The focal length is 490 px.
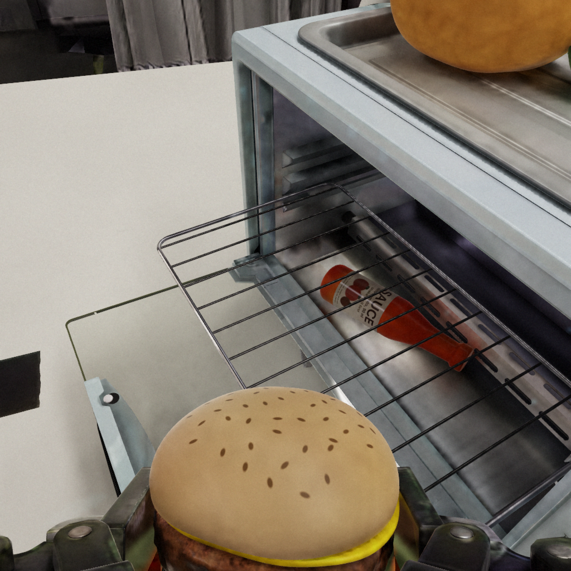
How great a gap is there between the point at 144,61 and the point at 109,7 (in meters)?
0.196

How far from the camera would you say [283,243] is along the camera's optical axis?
0.385m

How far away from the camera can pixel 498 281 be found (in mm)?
377

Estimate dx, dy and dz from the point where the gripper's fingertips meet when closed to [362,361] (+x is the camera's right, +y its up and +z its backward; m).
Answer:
(0.052, 0.017, -0.155)

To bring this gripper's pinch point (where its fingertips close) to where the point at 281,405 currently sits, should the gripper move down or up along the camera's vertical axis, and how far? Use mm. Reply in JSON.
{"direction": "up", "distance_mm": 32}

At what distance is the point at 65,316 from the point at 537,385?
339mm

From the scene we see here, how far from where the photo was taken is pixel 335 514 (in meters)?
0.110

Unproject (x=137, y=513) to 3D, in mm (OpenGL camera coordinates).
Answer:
(-37, -57, -123)

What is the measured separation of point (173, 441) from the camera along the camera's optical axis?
13.1cm

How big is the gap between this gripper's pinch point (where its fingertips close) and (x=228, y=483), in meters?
0.050

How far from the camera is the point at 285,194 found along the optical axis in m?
0.351

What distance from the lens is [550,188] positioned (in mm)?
161

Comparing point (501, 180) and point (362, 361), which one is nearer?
point (501, 180)

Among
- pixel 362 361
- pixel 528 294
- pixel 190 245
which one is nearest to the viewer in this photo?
pixel 362 361

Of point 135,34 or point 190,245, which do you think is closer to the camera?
point 190,245

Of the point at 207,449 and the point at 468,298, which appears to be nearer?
the point at 207,449

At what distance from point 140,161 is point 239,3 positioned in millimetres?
1441

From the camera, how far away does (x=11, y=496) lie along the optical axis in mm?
292

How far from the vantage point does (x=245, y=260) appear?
37.4 centimetres

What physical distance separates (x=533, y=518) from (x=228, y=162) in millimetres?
452

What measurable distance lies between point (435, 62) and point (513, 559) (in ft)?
0.777

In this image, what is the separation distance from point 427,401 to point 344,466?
20.2 centimetres

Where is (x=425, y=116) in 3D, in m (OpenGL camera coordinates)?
(0.056, 0.068, -0.197)

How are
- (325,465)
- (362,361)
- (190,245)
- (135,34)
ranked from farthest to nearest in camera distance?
(135,34) → (190,245) → (362,361) → (325,465)

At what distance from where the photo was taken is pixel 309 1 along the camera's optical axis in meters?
1.784

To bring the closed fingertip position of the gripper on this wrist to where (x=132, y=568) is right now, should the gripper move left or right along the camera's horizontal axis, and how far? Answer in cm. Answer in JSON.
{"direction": "left", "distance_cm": 2.4}

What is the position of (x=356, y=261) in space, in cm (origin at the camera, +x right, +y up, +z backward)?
(5.6, 1.9, -39.3)
